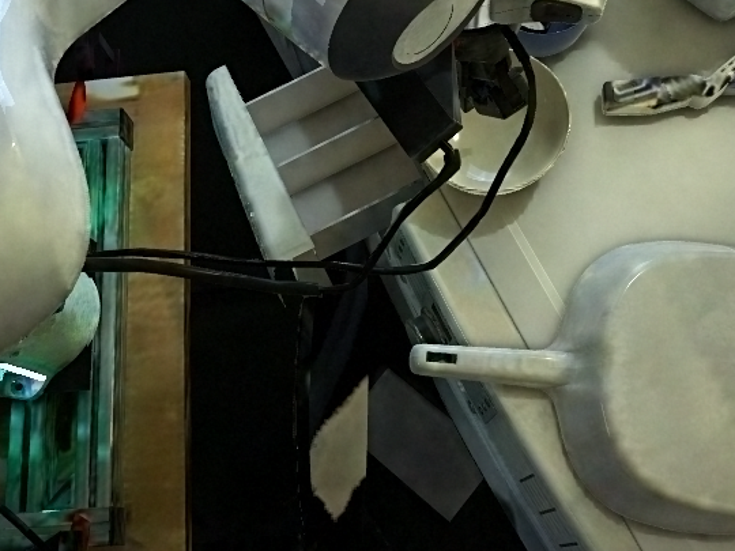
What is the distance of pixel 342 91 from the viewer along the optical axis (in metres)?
0.965

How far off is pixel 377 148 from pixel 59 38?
0.575m

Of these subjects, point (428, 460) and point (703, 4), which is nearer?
point (703, 4)

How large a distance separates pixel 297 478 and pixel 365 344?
521mm

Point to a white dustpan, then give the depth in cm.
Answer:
[664,416], 69.1 cm

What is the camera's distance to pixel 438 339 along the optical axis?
82.5 cm

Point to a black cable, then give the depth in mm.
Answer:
[15, 521], 848 mm

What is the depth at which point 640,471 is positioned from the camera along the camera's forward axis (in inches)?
26.73

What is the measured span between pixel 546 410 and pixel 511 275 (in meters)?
0.125

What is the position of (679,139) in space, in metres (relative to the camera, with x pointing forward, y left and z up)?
(0.798, -0.294, 0.128)

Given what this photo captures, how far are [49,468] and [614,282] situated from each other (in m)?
0.632

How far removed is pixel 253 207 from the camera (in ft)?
2.696

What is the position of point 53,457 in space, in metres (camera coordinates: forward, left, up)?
(0.940, 0.346, -0.201)

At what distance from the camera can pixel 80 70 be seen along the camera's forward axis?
1028 millimetres

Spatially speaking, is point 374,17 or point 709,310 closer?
point 374,17

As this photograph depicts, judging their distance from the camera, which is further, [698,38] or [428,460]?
[428,460]

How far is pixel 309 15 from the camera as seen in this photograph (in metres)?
0.401

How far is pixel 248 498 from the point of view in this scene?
1.762 metres

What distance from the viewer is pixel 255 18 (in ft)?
6.773
